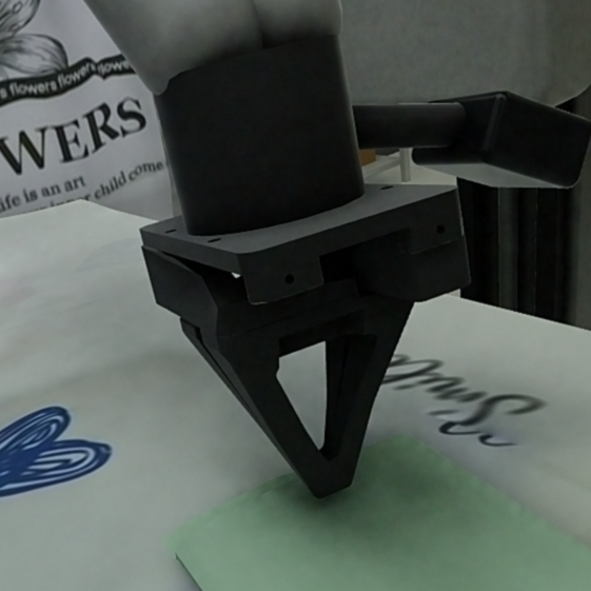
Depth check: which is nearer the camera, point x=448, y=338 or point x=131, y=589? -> Point x=131, y=589.
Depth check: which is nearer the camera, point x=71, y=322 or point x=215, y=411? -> Point x=215, y=411.
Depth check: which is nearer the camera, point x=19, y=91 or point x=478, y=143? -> Point x=478, y=143.
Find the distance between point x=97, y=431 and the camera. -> 34.7 centimetres.
